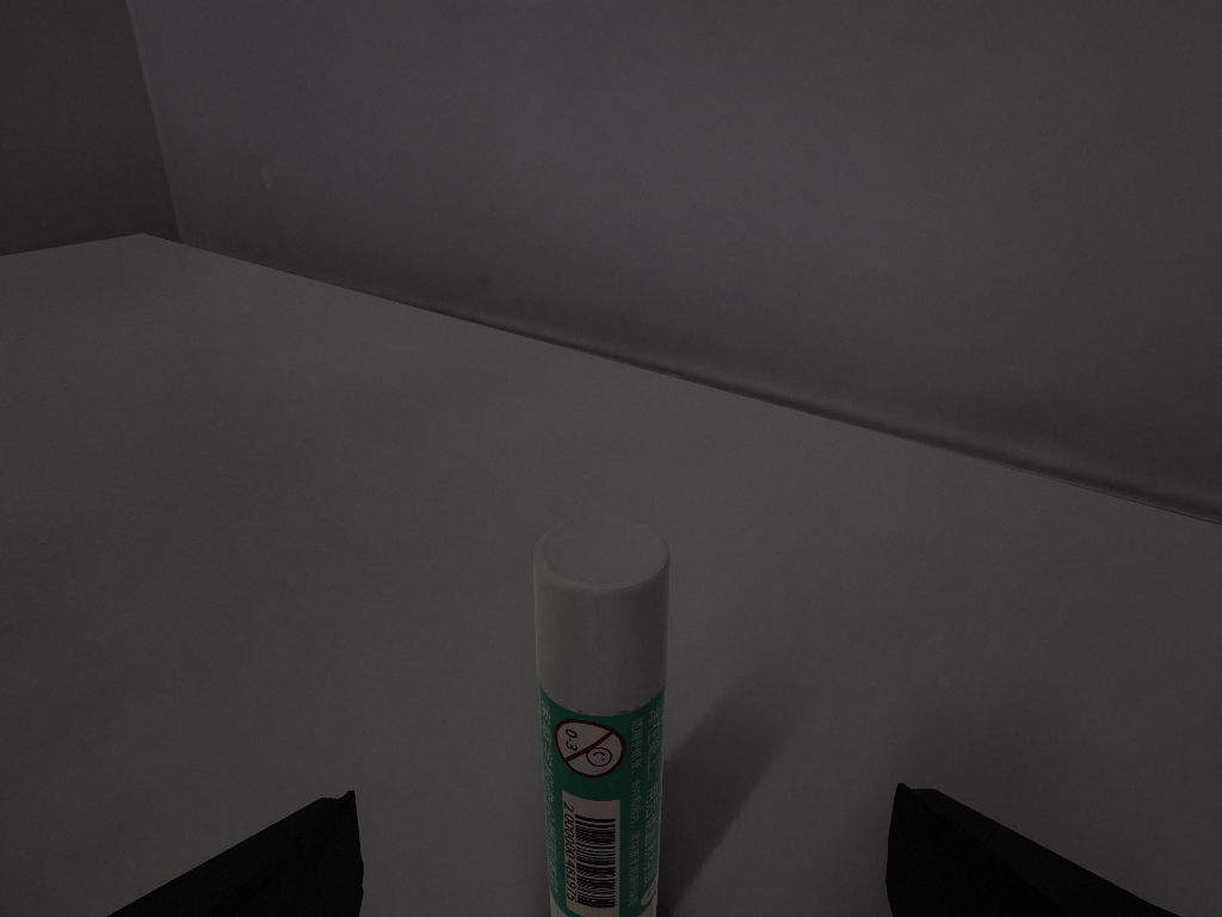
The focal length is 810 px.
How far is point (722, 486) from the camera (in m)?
0.296
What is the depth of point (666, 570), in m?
0.109
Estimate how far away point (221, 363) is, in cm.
41.1
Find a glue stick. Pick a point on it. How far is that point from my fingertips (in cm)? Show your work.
Where the fingertips would meet: pixel (625, 846), depth ≈ 9.3 cm
Glue stick: pixel (596, 660), depth ≈ 10.9 cm
Ahead = object depth - fingertip depth = 10.9 - 9.3 = 1.6 cm
Right of the fingertips ≈ -0.4 cm
Down from the fingertips ≈ -1.7 cm
Distance = √(ahead² + right² + down²) = √(1.6² + (-0.4)² + (-1.7)²) = 2.4 cm
